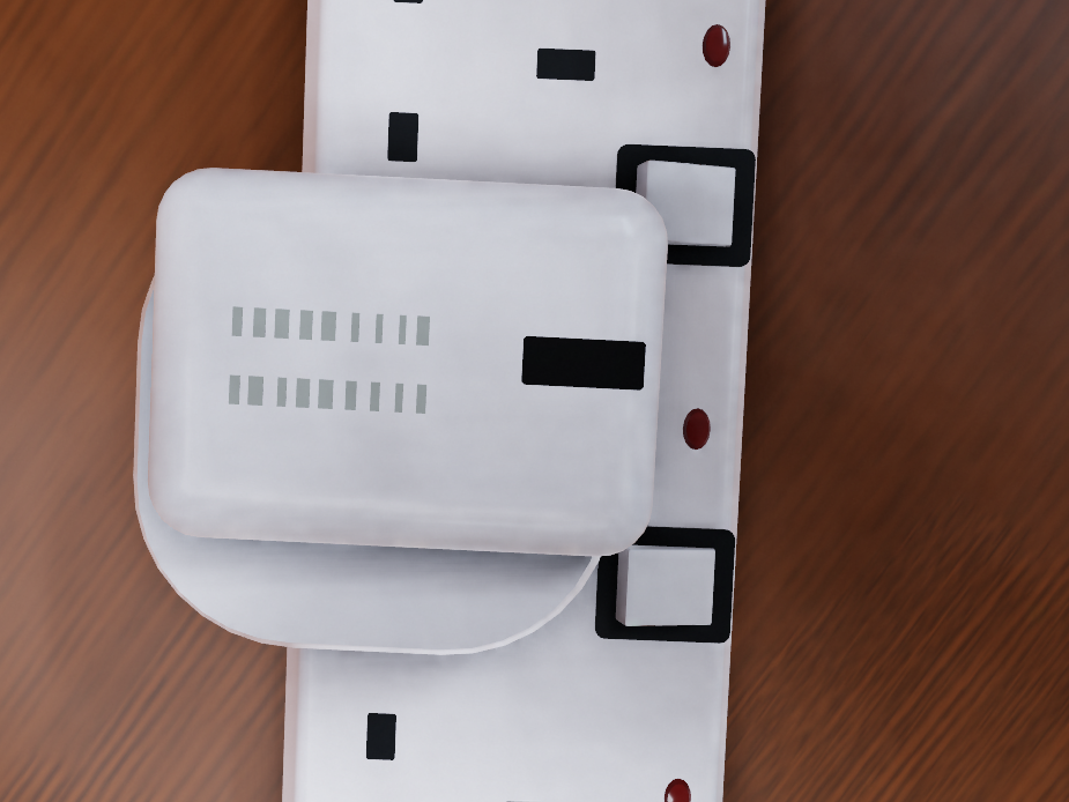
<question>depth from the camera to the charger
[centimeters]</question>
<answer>~10.2 centimeters.</answer>
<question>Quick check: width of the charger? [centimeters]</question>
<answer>~5.6 centimeters.</answer>
